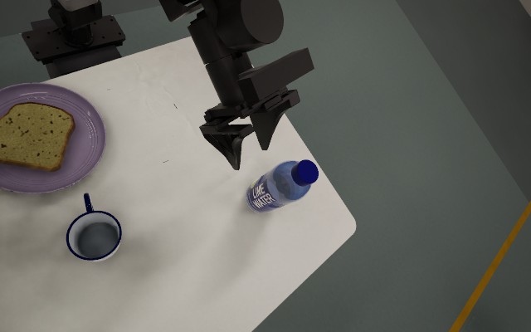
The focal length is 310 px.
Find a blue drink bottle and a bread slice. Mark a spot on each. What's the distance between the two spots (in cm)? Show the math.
Blue drink bottle: pixel (286, 178), depth ≈ 52.1 cm
Bread slice: pixel (42, 124), depth ≈ 53.1 cm
Difference across the image ≈ 42.2 cm
Depth difference = 53.1 - 52.1 = 1.0 cm
Total distance = sqrt(difference across the image^2 + depth difference^2) = sqrt(42.2^2 + 1.0^2) = 42.2 cm
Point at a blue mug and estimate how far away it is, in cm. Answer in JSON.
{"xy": [102, 236], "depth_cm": 53.5}
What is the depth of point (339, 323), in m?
1.536
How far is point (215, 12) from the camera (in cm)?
33.5
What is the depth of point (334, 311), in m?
1.543
